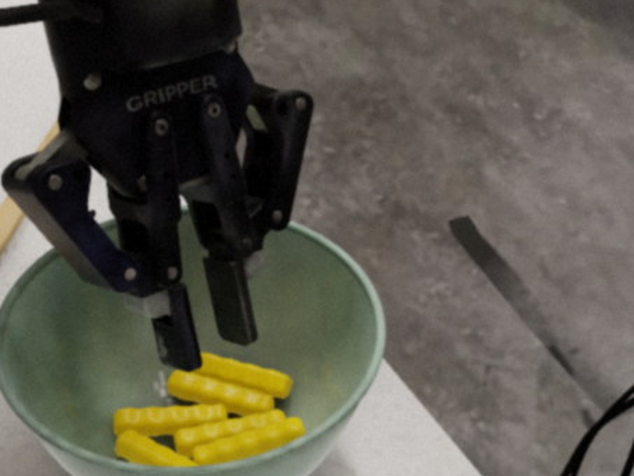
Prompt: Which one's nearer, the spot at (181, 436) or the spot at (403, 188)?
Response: spot at (181, 436)

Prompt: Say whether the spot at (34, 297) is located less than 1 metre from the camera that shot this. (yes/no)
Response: yes

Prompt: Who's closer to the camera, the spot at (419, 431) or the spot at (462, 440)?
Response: spot at (419, 431)

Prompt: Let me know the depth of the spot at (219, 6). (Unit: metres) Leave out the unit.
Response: 0.465

